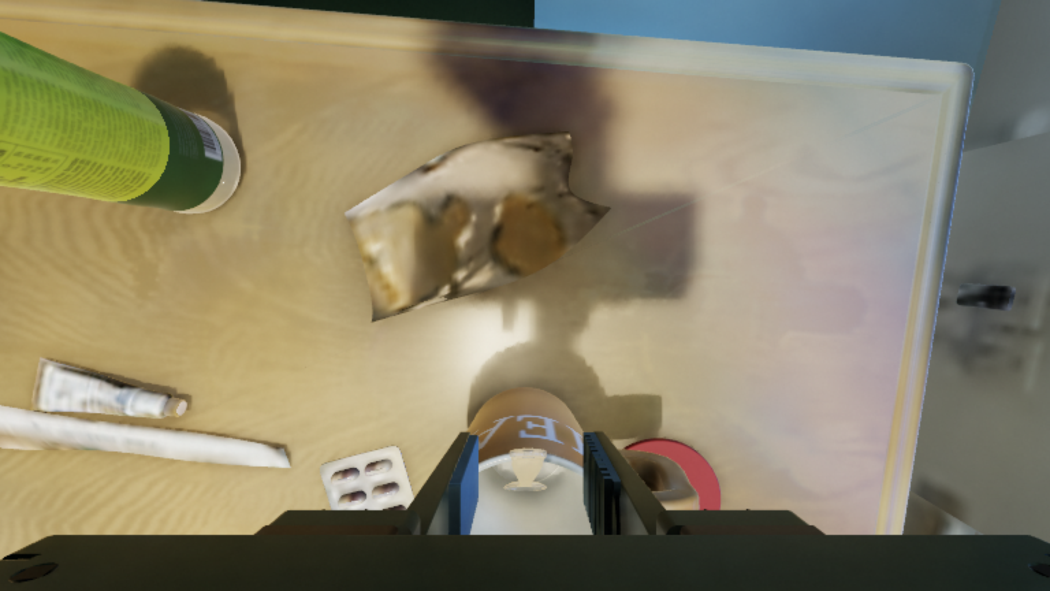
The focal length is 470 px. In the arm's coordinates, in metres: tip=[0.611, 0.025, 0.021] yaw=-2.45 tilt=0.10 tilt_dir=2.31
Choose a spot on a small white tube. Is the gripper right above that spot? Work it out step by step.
Small white tube: pixel (51, 394)
Spot straight below the gripper: (531, 461)
Gap right in the image ≈ -0.320 m
Gap up in the image ≈ -0.018 m, ignoring height (the point only appears above the landing spot because of the viewpoint)
Image right, in the arm's axes = (cos(yaw), sin(yaw)) = (cos(-2.45), sin(-2.45)) = (-0.770, -0.638)
Image up, in the arm's axes = (-sin(yaw), cos(yaw)) = (0.638, -0.770)
Move = gap right × image right + gap up × image up = -0.320 × (-0.770, -0.638) + (-0.018) × (0.638, -0.770) = (0.235, 0.218) m
Target = tip + move = (0.611, 0.025) + (0.235, 0.218) = (0.846, 0.243) m
Length of the move = √(0.235² + 0.218²) = 0.321 m
Lined up (within 0.02 m)? 0.321 ≥ 0.02, so no
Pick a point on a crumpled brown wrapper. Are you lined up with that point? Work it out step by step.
Crumpled brown wrapper: pixel (510, 215)
Spot straight below the gripper: (531, 461)
Gap right in the image ≈ -0.011 m
Gap up in the image ≈ 0.098 m
Image right, in the arm's axes = (cos(yaw), sin(yaw)) = (cos(-2.45), sin(-2.45)) = (-0.770, -0.638)
Image up, in the arm's axes = (-sin(yaw), cos(yaw)) = (0.638, -0.770)
Move = gap right × image right + gap up × image up = -0.011 × (-0.770, -0.638) + 0.098 × (0.638, -0.770) = (0.071, -0.068) m
Target = tip + move = (0.611, 0.025) + (0.071, -0.068) = (0.682, -0.043) m
Length of the move = √(0.071² + (-0.068)²) = 0.098 m
Lined up (within 0.02 m)? 0.098 ≥ 0.02, so no
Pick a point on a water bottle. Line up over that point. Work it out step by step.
Water bottle: pixel (163, 141)
Spot straight below the gripper: (531, 461)
Gap right in the image ≈ -0.186 m
Gap up in the image ≈ 0.132 m
Image right, in the arm's axes = (cos(yaw), sin(yaw)) = (cos(-2.45), sin(-2.45)) = (-0.770, -0.638)
Image up, in the arm's axes = (-sin(yaw), cos(yaw)) = (0.638, -0.770)
Move = gap right × image right + gap up × image up = -0.186 × (-0.770, -0.638) + 0.132 × (0.638, -0.770) = (0.227, 0.017) m
Target = tip + move = (0.611, 0.025) + (0.227, 0.017) = (0.838, 0.042) m
Length of the move = √(0.227² + 0.017²) = 0.228 m
Lined up to begin with (within 0.02 m)? 0.228 ≥ 0.02, so no
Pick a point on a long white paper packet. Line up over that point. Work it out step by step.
Long white paper packet: pixel (123, 437)
Spot straight below the gripper: (531, 461)
Gap right in the image ≈ -0.276 m
Gap up in the image ≈ -0.049 m, ignoring height (the point only appears above the landing spot because of the viewpoint)
Image right, in the arm's axes = (cos(yaw), sin(yaw)) = (cos(-2.45), sin(-2.45)) = (-0.770, -0.638)
Image up, in the arm's axes = (-sin(yaw), cos(yaw)) = (0.638, -0.770)
Move = gap right × image right + gap up × image up = -0.276 × (-0.770, -0.638) + (-0.049) × (0.638, -0.770) = (0.181, 0.214) m
Target = tip + move = (0.611, 0.025) + (0.181, 0.214) = (0.792, 0.239) m
Length of the move = √(0.181² + 0.214²) = 0.280 m
Lined up to begin with (within 0.02 m)? 0.280 ≥ 0.02, so no
